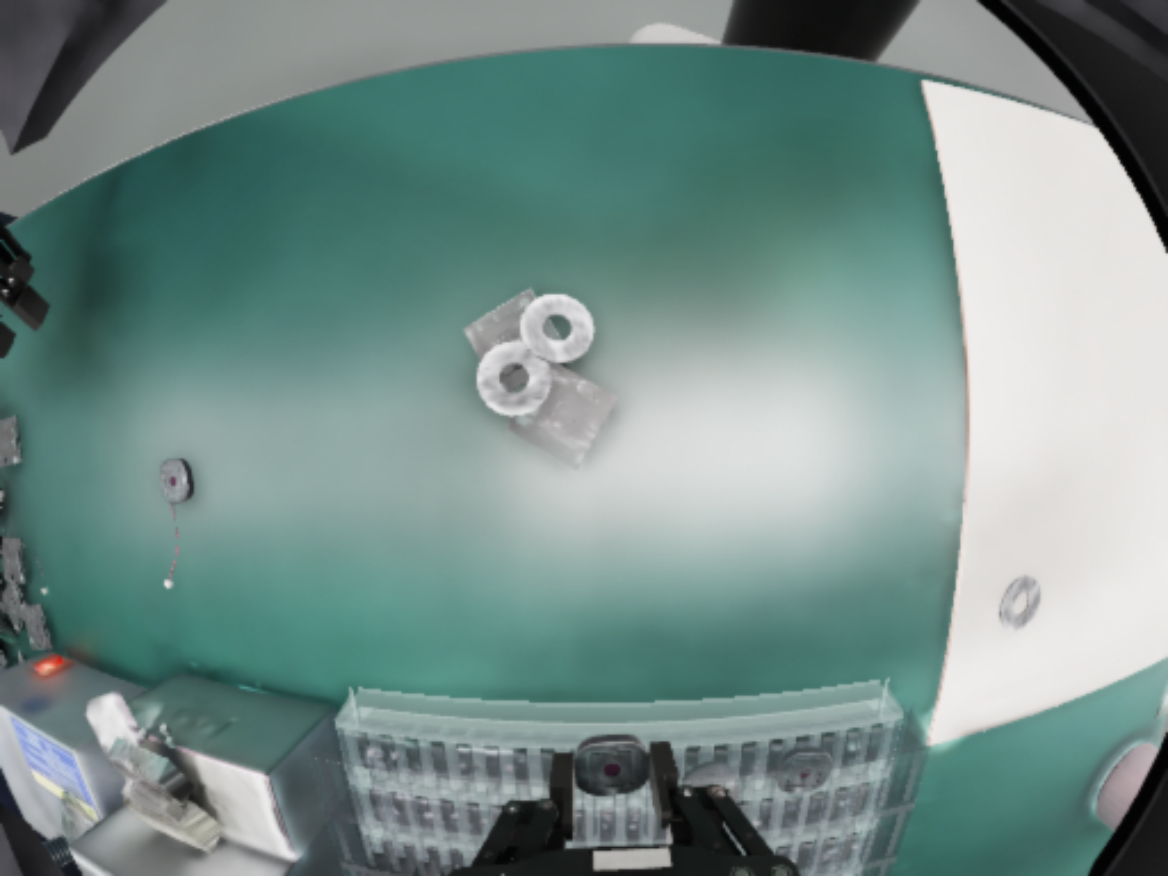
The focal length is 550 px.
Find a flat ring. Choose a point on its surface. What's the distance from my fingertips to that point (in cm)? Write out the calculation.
Where the fingertips would meet: at (611, 764), depth ~ 17.3 cm
Flat ring: at (578, 341), depth ~ 24.8 cm
Forward = object depth - fingertip depth = 24.8 - 17.3 = 7.5 cm
Right of the fingertips ~ -1.2 cm
Down from the fingertips ~ -16.1 cm
Straight-line distance = sqrt(forward**2 + right**2 + down**2) = sqrt(7.5**2 + (-1.2)**2 + (-16.1)**2) = 17.8 cm
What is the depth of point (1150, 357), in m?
0.23
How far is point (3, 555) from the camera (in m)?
0.28
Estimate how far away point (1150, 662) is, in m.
0.23
